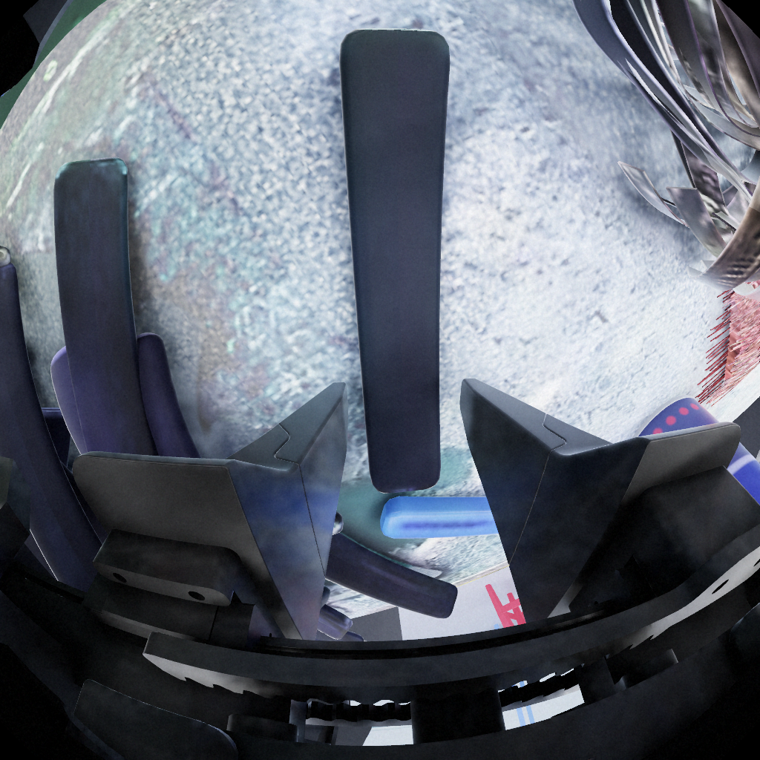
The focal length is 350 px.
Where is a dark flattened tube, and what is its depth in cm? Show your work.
Location: (399, 280)
Edges: (351, 260), (440, 260)
Size in the image = 440 - 351 = 89 px
Physical size ≈ 2.5 cm
Distance = focal length × physical size / size in the image = 350 × 2.5 / 89 = 9.8 cm
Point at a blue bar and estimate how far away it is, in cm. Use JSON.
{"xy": [471, 521], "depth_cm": 15.7}
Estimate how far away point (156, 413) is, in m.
0.096
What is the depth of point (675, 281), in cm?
11.1
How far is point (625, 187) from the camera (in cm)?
9.1
